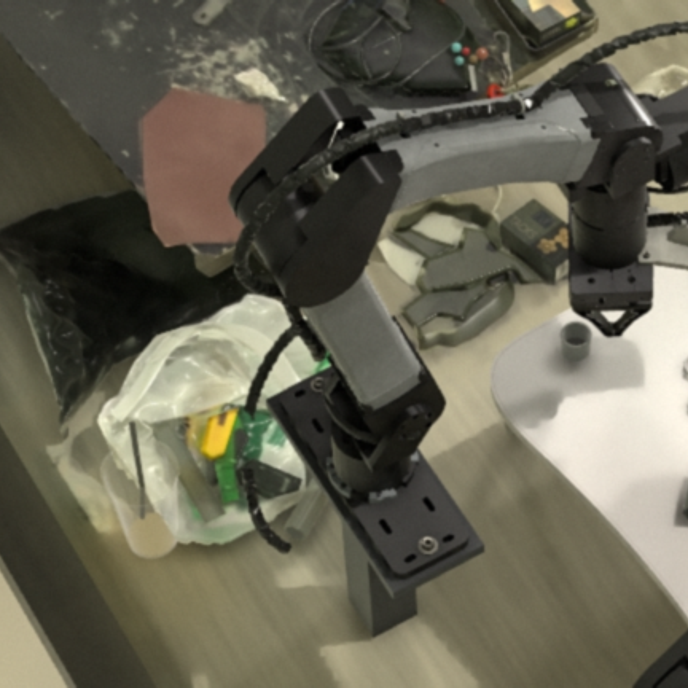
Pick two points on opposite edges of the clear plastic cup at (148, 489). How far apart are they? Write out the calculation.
True size ≈ 6.1 cm
Opposite edges: (105, 489), (176, 489)
Size in pixels = 176 - 105 = 71 px
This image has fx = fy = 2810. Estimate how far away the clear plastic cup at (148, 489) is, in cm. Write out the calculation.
Depth = focal length · true size / size in pixels = 2810 · 6.1 / 71 = 241.4 cm
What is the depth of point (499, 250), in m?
2.671
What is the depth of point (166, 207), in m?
2.453
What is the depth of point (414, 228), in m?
2.703
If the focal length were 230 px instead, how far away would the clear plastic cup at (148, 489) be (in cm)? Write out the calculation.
Depth = focal length · true size / size in pixels = 230 · 6.1 / 71 = 19.8 cm
